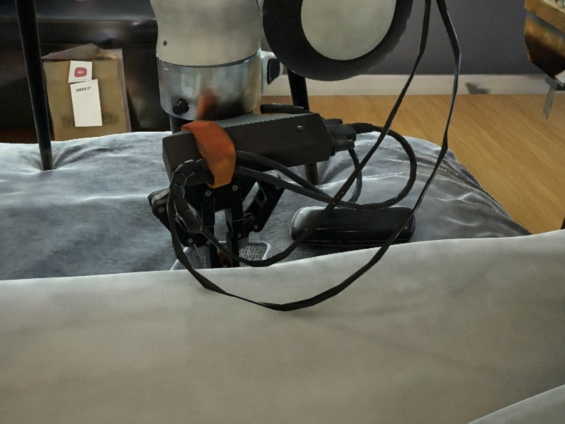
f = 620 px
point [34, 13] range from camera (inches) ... 32.9
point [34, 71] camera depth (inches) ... 35.1
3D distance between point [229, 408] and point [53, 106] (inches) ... 68.1
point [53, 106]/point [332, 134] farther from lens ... point [53, 106]
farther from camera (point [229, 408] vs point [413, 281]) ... point [413, 281]
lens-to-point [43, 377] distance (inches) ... 13.3
